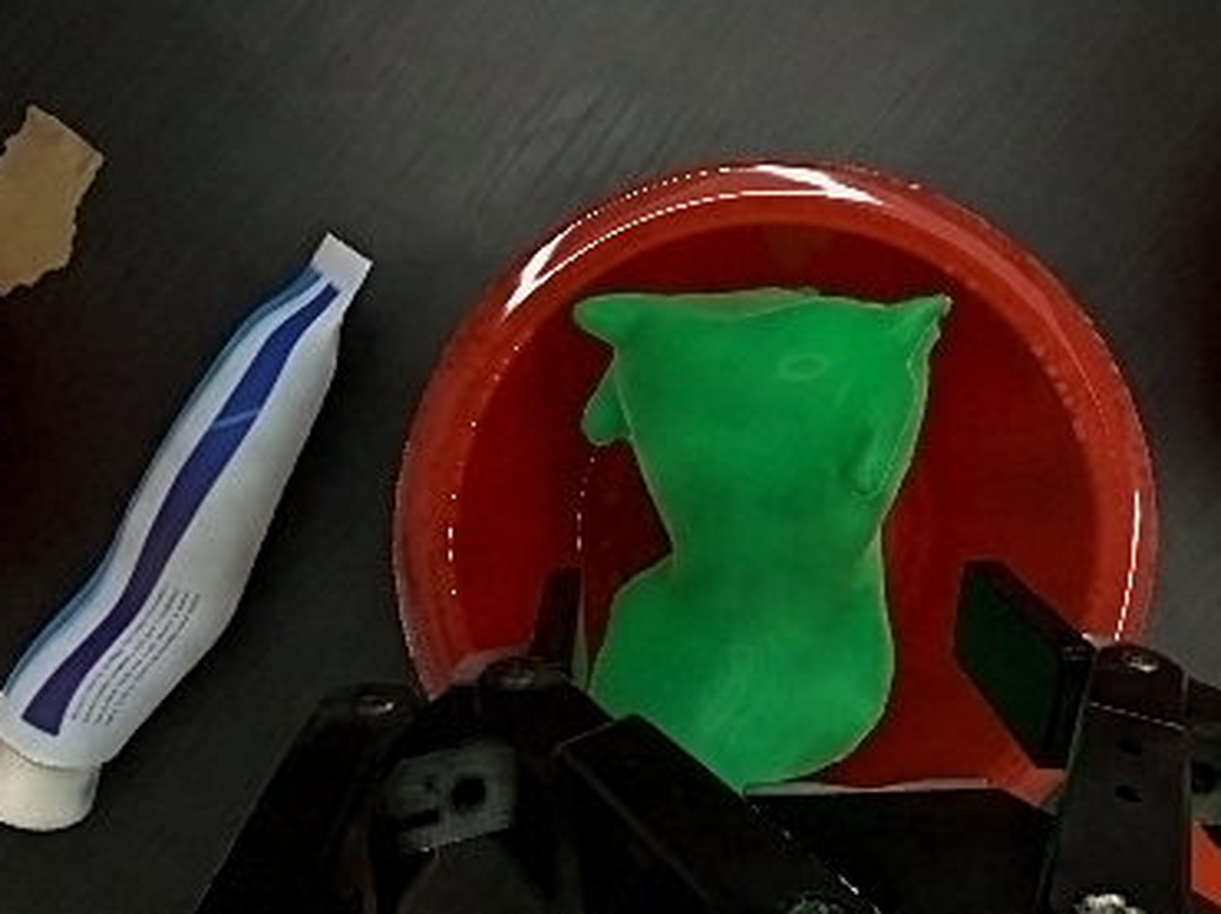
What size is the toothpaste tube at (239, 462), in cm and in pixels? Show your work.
Real span ≈ 15.4 cm
Edges: (44, 764), (369, 262)
Apparent span = √((369 − 44)² + (764 − 262)²) = 598 px
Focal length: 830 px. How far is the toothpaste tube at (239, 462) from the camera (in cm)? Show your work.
Depth = focal length × real span ÷ apparent span = 830 × 15.4 ÷ 598 = 21.4 cm
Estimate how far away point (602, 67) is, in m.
0.233
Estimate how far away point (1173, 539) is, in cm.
24.4
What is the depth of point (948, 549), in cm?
23.5
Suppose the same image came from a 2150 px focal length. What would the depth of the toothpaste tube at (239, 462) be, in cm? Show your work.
Depth = focal length × real span ÷ apparent span = 2150 × 15.4 ÷ 598 = 55.4 cm
